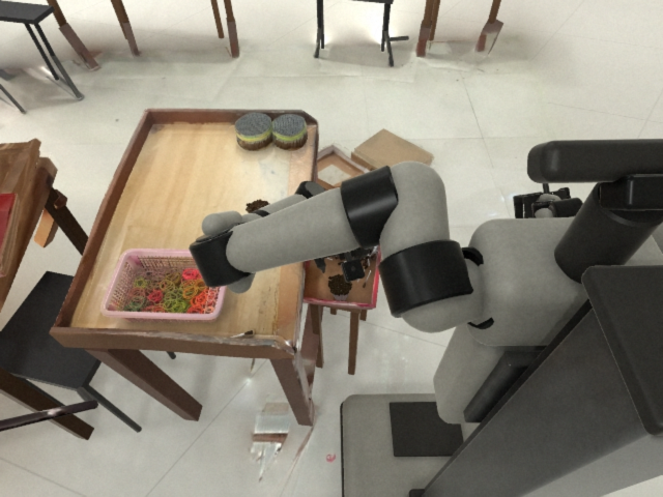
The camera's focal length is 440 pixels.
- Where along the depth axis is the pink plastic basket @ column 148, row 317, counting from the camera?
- ~85 centimeters
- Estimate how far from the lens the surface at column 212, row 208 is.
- ~111 centimeters
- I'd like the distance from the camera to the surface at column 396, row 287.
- ~47 centimeters
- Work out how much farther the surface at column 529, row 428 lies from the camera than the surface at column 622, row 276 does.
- ~13 centimeters
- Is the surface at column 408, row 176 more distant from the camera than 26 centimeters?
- yes
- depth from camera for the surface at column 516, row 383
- ~53 centimeters
